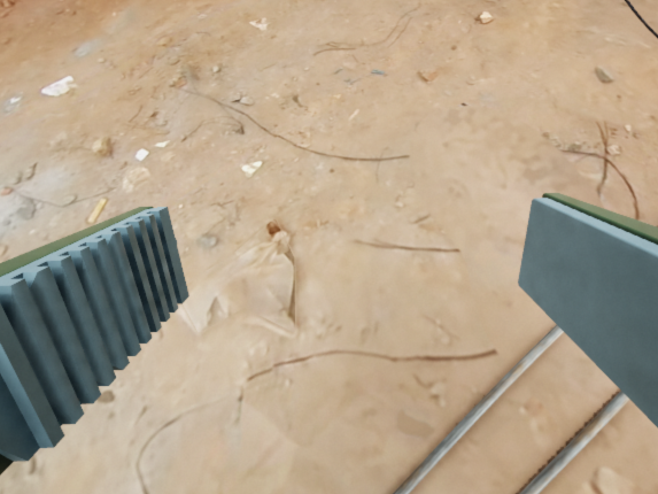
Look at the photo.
Looking at this photo, what's the depth of the loose rebar bar at pixel [488, 402]? No need to be exact. Reply in plain English.
Close to 26 cm.
Looking at this photo, what's the depth of the spot at pixel [339, 341]? No need to be exact. Reply in plain English.
Close to 30 cm.
Looking at this photo, what's the depth of the spot at pixel [439, 222]? No need to be exact. Reply in plain English.
Close to 34 cm.
Looking at this photo, what's the depth of the plastic bag scrap at pixel [258, 279]? No need to be exact. Reply in plain English.
Close to 33 cm.
Looking at this photo, what's the depth of the spot at pixel [521, 123]? No need to be exact. Reply in plain English.
Close to 38 cm.
